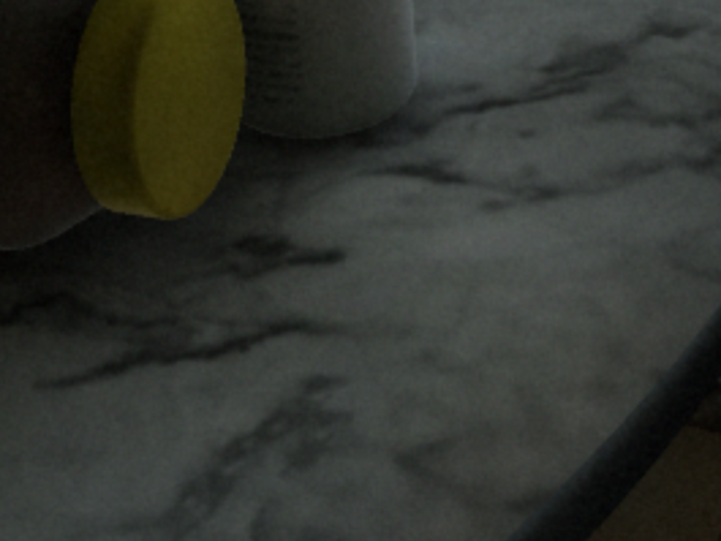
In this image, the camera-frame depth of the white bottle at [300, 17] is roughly 16.0 inches.
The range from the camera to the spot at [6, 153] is 14.1 inches.
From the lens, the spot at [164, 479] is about 13.2 inches away.
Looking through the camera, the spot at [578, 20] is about 18.5 inches away.
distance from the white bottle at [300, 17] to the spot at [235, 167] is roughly 1.6 inches
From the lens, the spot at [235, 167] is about 16.6 inches away.
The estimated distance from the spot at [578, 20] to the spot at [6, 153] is 7.1 inches.
